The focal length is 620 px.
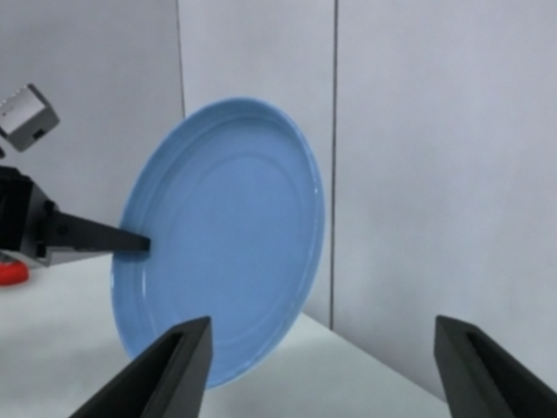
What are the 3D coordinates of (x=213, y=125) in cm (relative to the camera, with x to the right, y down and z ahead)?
(-4.7, -6.0, 45.4)

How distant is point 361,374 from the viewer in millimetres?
579

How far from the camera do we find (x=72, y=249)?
0.473m

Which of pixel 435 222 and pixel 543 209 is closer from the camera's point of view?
pixel 543 209

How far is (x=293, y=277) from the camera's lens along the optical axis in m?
0.377

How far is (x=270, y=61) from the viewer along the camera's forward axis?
700mm

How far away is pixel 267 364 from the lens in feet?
1.971

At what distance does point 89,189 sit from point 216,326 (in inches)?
21.29

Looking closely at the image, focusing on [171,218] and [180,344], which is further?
[171,218]

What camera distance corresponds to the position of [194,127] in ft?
1.512

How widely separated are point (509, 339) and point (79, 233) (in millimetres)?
332

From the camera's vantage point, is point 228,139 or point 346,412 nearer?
point 228,139

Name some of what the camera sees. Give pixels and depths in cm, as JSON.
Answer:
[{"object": "blue plate", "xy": [225, 181], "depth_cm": 44.7}]

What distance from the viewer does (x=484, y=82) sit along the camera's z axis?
45.1cm

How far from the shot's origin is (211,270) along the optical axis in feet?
1.414

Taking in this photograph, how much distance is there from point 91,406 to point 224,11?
0.744 m

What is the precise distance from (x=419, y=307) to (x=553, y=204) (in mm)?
171

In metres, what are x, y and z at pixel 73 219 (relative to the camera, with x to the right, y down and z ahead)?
(-0.148, 0.008, 0.460)
